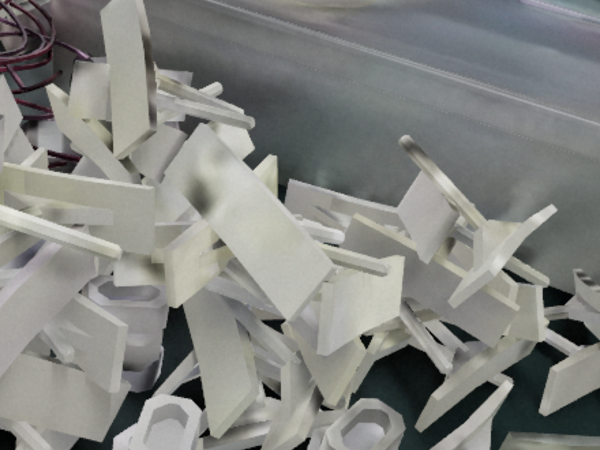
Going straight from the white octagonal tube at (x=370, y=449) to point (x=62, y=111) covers 8.8 cm.
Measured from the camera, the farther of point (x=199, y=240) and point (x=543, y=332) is point (x=543, y=332).
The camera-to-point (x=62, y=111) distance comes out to 18.5 cm.
